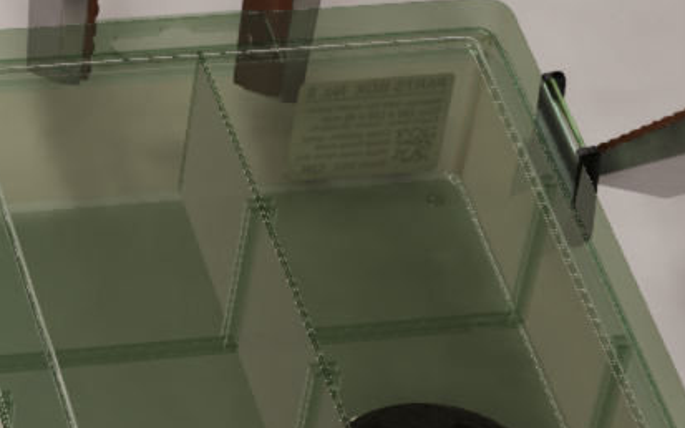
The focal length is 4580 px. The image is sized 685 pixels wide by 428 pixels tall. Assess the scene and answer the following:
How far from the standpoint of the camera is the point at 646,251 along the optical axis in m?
0.986

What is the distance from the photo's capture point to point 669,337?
3.172ft

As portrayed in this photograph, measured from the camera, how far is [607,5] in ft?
3.438

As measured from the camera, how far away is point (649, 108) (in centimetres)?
102.2

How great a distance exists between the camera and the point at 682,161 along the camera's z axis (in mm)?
919

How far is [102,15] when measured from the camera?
3.342ft
